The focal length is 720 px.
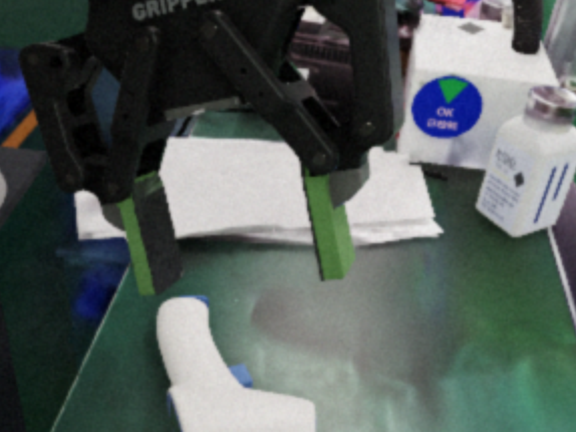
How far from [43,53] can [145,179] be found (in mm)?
62

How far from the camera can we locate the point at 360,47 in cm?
23.2

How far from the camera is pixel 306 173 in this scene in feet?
0.825

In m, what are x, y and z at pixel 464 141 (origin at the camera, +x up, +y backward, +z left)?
(0.071, -0.709, -0.168)

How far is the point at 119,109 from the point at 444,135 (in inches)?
19.61

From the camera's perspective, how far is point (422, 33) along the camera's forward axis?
0.749 metres

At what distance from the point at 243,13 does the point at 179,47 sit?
27mm

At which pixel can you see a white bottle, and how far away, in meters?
[518,169], 0.626 meters

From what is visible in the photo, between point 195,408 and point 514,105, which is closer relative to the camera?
point 195,408

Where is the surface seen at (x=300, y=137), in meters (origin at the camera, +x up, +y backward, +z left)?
(0.026, -0.245, -0.004)

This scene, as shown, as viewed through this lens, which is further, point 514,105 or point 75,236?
point 75,236

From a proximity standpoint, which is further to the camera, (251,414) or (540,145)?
(540,145)

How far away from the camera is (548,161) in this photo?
608 millimetres

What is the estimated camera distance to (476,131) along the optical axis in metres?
0.702

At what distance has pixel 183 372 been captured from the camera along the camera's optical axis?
45.7 cm

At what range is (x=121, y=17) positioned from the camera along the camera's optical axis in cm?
25.5

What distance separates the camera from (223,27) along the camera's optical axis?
0.783ft

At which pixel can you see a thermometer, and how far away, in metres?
[193, 362], 0.461 metres

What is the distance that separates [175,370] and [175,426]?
4.0cm
